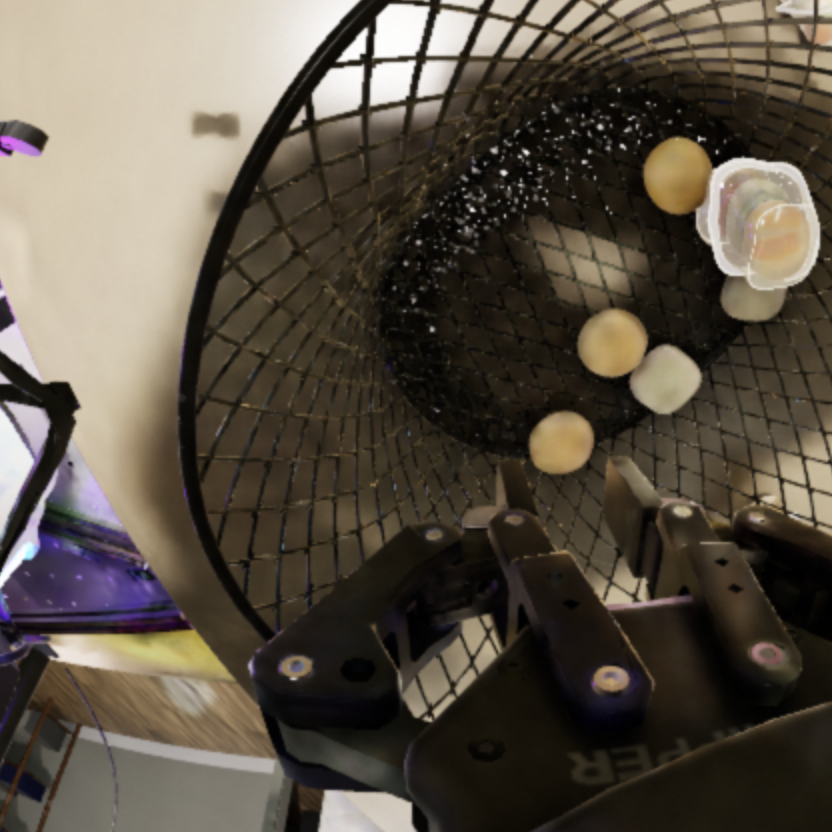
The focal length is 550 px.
- the round tan disc @ column 603, row 339 measured width: 23 mm
- breadth of the candy @ column 571, row 447: 24 mm
- the candy @ column 571, row 447-the black wire mesh bowl @ column 187, row 421 closer to camera: the black wire mesh bowl
- the packaged candy @ column 755, row 243 depth (from camera): 133 mm
- the round tan disc @ column 603, row 339 distance from viewpoint: 175 mm
